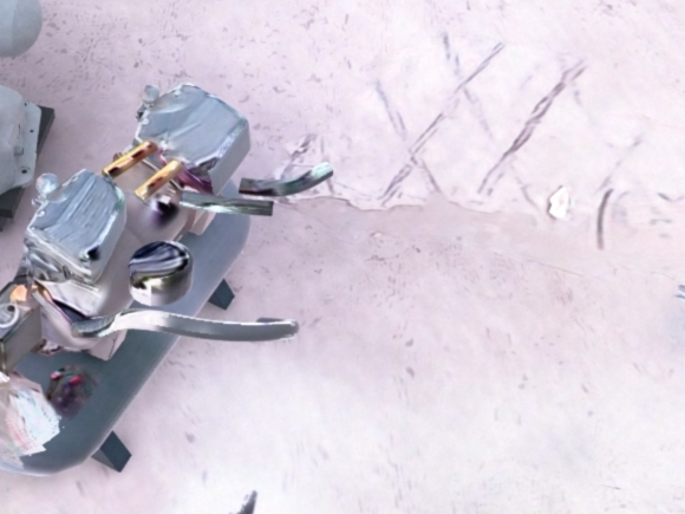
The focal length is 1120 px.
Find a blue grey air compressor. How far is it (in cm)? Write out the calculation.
Pixel: (64, 366)
Opposite edges: (46, 475), (244, 117)
Apparent span = sqrt((244 - 46)**2 + (475 - 117)**2) = 409 px
Actual span ~ 49.8 cm
Depth = focal length * actual span / apparent span = 1120 * 49.8 / 409 = 136.4 cm
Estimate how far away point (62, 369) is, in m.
1.352
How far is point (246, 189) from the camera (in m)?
1.326
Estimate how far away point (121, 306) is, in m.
1.291
